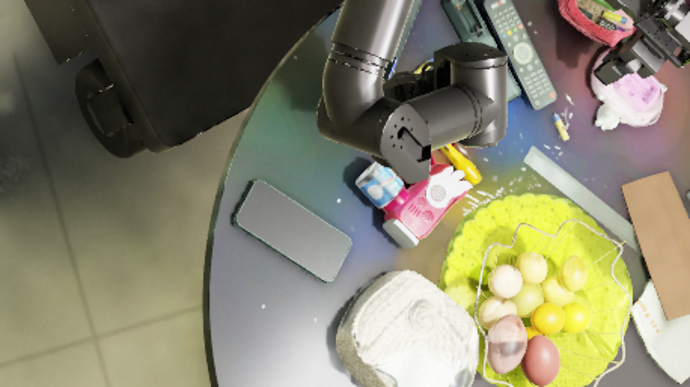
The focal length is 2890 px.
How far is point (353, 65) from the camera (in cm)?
369.8
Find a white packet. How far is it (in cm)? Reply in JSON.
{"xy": [675, 359], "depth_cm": 444.8}
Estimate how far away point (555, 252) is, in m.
4.406
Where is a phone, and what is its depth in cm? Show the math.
Pixel: (318, 249)
Endpoints: (243, 198), (341, 263)
Size in pixels = √((341 − 243)² + (263 − 198)²) = 118 px
Actual size ≈ 17.7 cm
Depth = focal length × actual size / size in pixels = 2890 × 17.7 / 118 = 433.5 cm
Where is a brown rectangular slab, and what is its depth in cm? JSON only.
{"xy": [675, 294], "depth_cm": 445.7}
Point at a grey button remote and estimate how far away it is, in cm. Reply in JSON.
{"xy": [532, 83], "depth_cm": 442.3}
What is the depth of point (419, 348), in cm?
420.4
